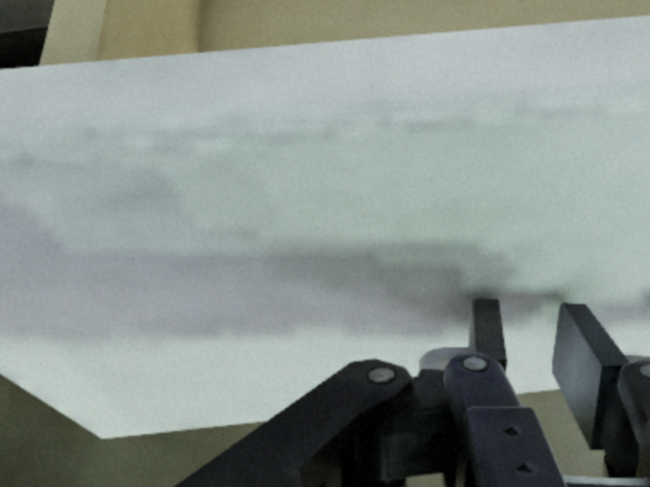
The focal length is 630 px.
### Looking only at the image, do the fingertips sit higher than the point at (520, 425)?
Yes.

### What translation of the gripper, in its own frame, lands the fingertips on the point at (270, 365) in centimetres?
7.4cm left, 1.8cm down and 1.2cm forward from the fingertips.

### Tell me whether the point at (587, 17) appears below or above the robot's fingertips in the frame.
In the frame, the point at (587, 17) is above the robot's fingertips.

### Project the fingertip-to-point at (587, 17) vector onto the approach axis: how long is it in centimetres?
Approximately 13.7cm.

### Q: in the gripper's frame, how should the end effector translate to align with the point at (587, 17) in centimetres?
Just 4.1cm right and 8.4cm up.

